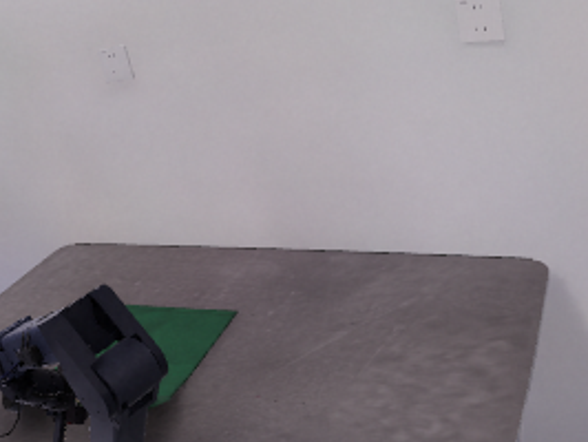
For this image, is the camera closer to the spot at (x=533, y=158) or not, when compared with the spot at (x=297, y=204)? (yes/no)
yes
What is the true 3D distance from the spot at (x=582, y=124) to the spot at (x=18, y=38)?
1.40 m
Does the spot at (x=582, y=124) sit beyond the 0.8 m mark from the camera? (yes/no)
yes
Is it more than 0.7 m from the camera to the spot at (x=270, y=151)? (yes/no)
yes
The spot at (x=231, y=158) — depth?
1.57 m
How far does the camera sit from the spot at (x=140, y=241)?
1.82 m
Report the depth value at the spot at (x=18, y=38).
1.66 m
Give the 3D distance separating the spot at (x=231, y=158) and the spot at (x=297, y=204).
0.19 m
